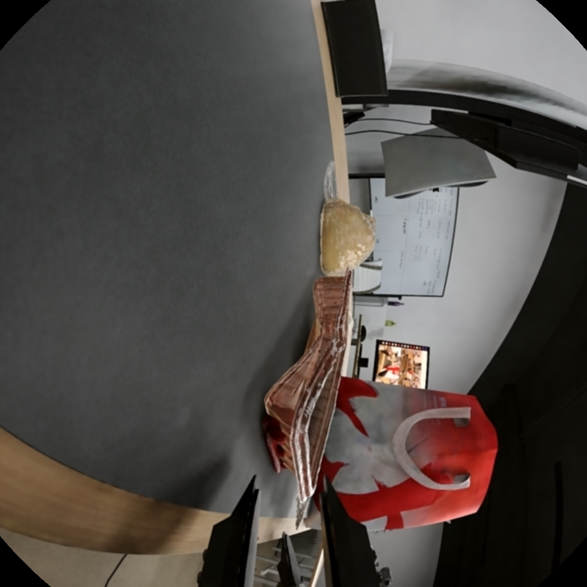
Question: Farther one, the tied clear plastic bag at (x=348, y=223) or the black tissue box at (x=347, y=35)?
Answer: the black tissue box

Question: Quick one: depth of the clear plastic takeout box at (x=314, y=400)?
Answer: 122mm

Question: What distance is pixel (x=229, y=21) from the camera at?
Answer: 65mm

